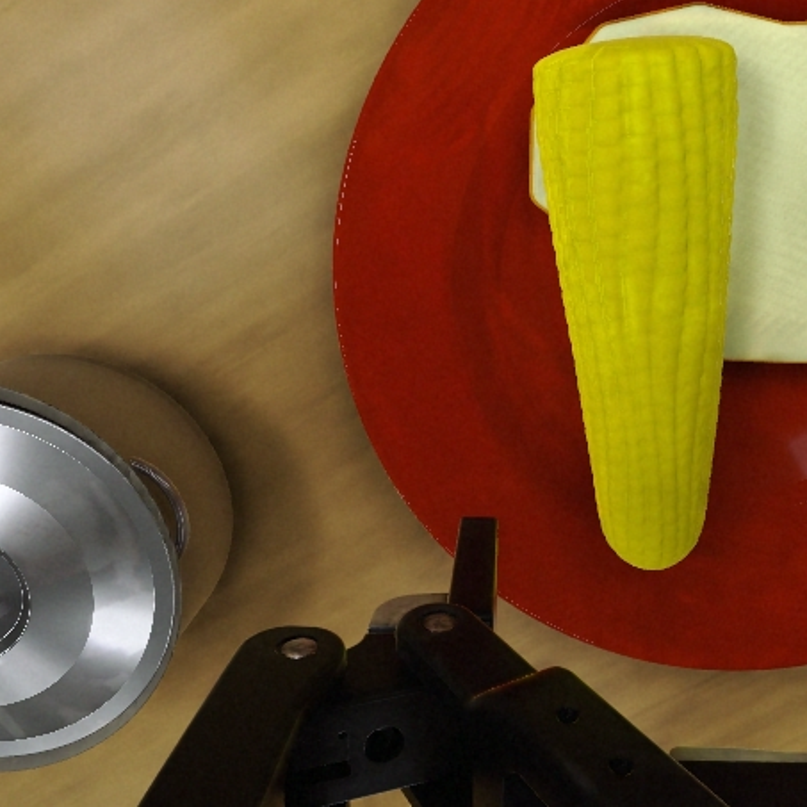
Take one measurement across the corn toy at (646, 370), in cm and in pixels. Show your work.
Real size ≈ 14.0 cm
Edges: (633, 37), (654, 569)
Apparent size = √((654 - 633)² + (569 - 37)²) = 532 px
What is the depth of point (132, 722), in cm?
30.6
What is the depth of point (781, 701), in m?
0.299
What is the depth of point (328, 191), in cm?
26.2
